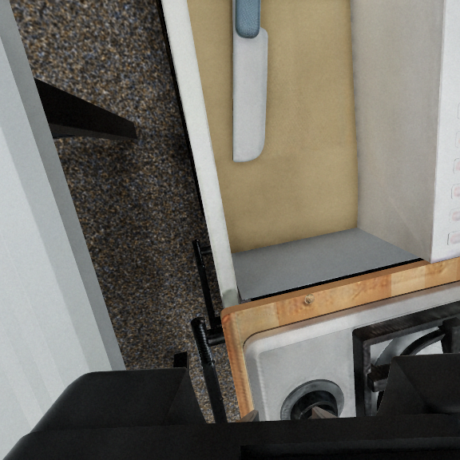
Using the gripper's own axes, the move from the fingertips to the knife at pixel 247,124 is 25 millimeters left, 144 millimeters up and 157 millimeters forward.
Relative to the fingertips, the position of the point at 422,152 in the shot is higher.
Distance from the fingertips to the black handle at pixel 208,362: 171 millimeters.
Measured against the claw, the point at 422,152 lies right.
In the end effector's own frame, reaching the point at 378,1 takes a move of 76 millimeters right, 232 millimeters up and 151 millimeters forward.
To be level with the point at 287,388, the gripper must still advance 51 millimeters.
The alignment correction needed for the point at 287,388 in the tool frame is 5 millimeters right and 36 millimeters down.
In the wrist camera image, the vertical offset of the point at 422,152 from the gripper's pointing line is 122 millimeters up.
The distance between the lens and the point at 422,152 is 204 millimeters.
